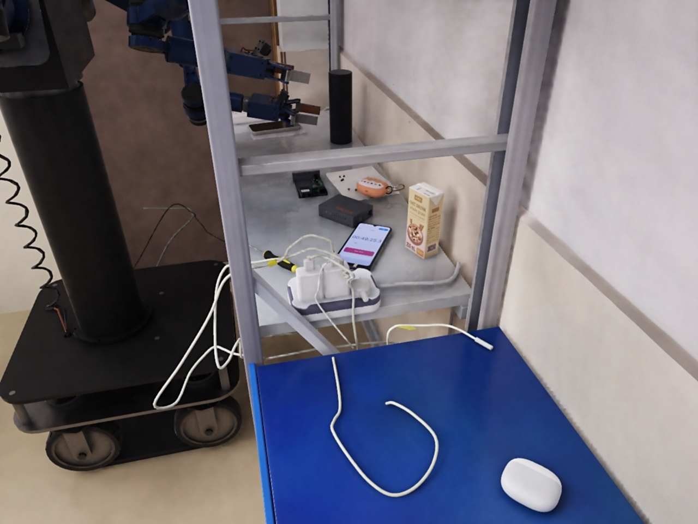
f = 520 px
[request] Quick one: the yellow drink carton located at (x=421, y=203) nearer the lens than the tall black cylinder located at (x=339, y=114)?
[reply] Yes
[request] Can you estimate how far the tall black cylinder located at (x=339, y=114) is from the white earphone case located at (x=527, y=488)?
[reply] 112.5 cm
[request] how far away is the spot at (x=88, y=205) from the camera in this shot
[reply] 112.5 cm
